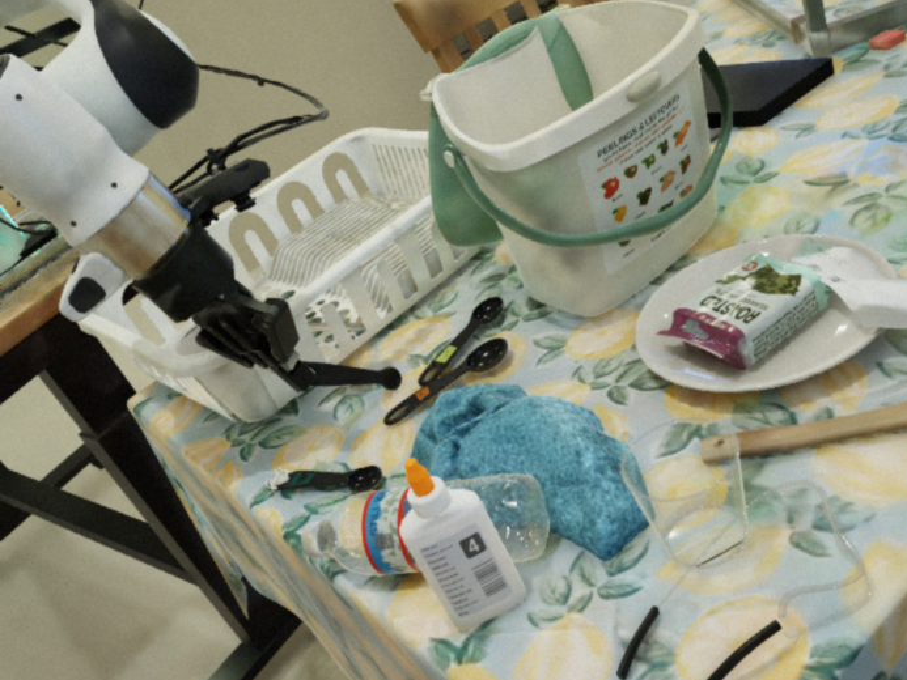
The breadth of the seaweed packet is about 11.3 centimeters.
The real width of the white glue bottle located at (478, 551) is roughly 5.8 centimeters.
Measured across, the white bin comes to 29.6 centimeters.
